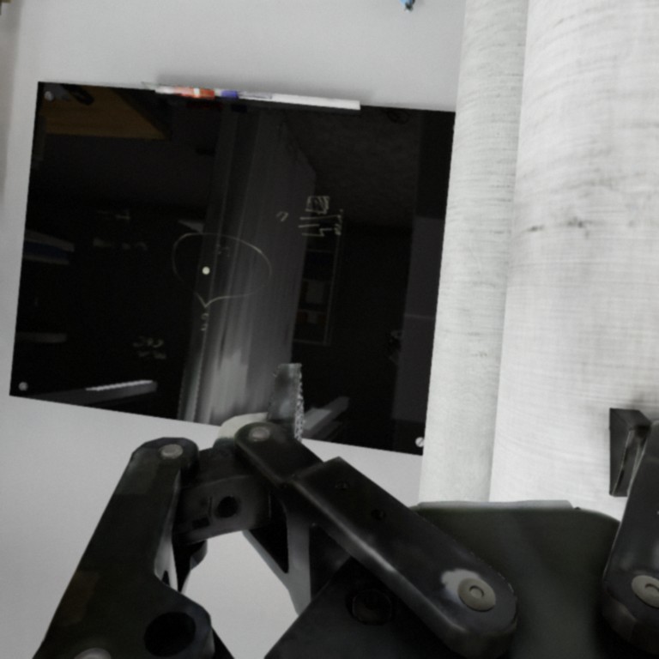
- Relative to the camera, is the spot at (539, 644) farther off than the spot at (306, 173)? Yes or no?
- no
- I want to know how far the spot at (658, 624) is from the spot at (306, 173). Tell me briefly.
- About 1357 mm apart.
- How much further away from here is the spot at (140, 299) than the spot at (658, 624)? Tell me briefly.
- Around 1337 mm deeper.
